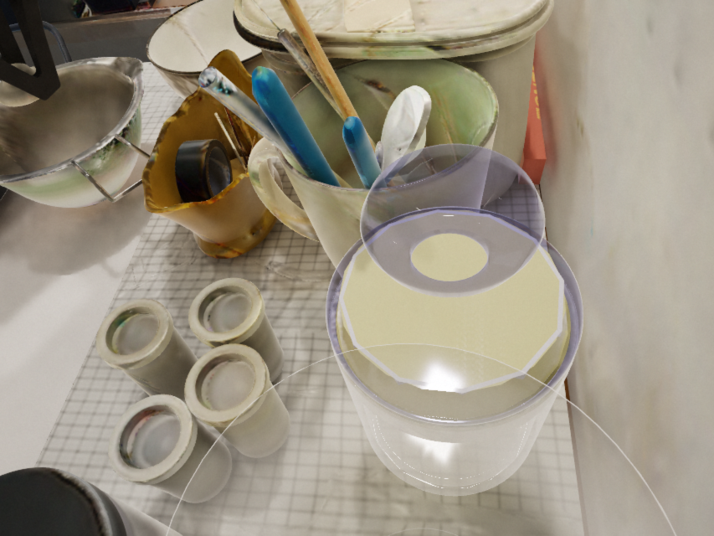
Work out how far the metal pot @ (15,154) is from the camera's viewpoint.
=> about 36.3 cm
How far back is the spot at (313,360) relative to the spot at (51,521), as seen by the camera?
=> about 11.8 cm
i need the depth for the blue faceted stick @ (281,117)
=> about 17.7 cm
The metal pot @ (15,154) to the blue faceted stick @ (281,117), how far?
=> about 28.6 cm
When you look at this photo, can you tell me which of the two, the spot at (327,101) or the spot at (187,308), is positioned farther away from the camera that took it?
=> the spot at (187,308)
